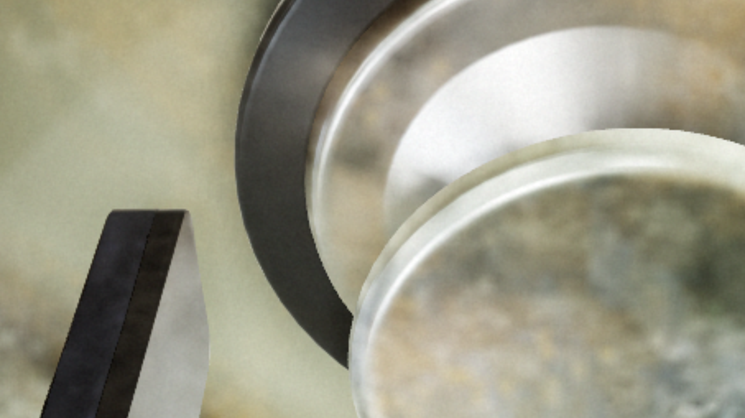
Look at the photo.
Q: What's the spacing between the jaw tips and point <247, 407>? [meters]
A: 0.066
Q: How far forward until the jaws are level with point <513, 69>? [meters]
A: 0.007
